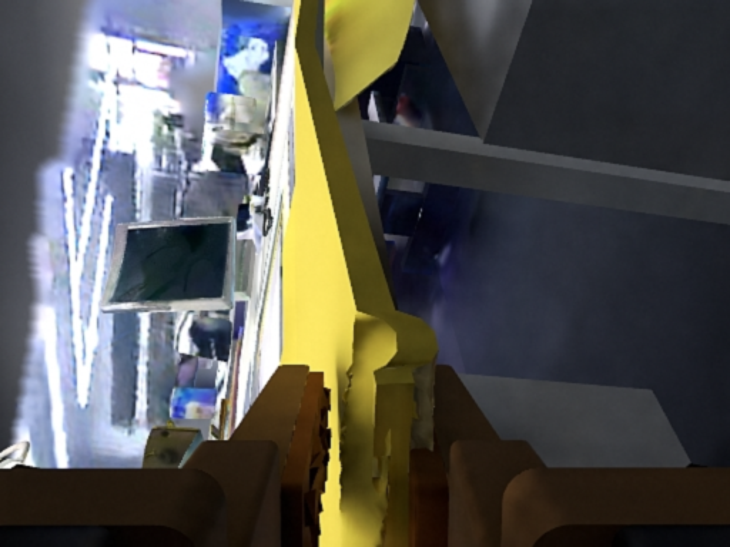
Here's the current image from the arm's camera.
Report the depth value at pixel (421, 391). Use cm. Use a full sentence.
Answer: From the viewpoint of this photo, pixel (421, 391) is 7.1 cm away.
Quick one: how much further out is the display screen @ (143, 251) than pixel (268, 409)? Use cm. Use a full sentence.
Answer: Measured from the camera, the display screen @ (143, 251) sits behind pixel (268, 409) by 107.7 cm.
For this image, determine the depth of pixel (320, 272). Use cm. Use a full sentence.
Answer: The distance from the camera to pixel (320, 272) is 11.4 cm.
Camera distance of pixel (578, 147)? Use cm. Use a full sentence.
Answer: Relative to the camera, pixel (578, 147) sits at a depth of 62.0 cm.
